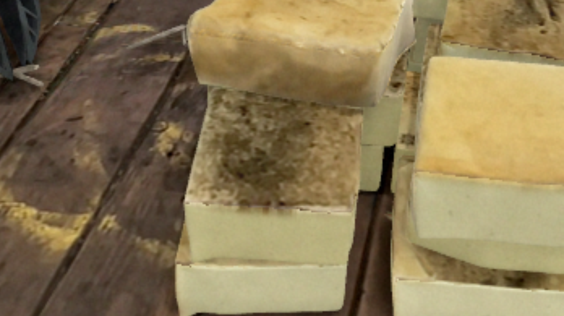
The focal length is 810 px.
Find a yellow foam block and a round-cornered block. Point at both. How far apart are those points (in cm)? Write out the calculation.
Yellow foam block: pixel (333, 41), depth ≈ 50.5 cm
Round-cornered block: pixel (483, 169), depth ≈ 42.7 cm
Gap in the image plane ≈ 10.9 cm
Depth gap = 50.5 - 42.7 = 7.8 cm
Distance = √(gap in the image plane² + depth gap²) = √(10.9² + 7.8²) = 13.4 cm
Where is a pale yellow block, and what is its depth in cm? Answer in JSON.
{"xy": [418, 300], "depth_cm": 49.9}
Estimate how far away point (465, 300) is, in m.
0.498
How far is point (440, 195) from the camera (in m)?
0.429
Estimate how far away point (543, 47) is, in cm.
51.7
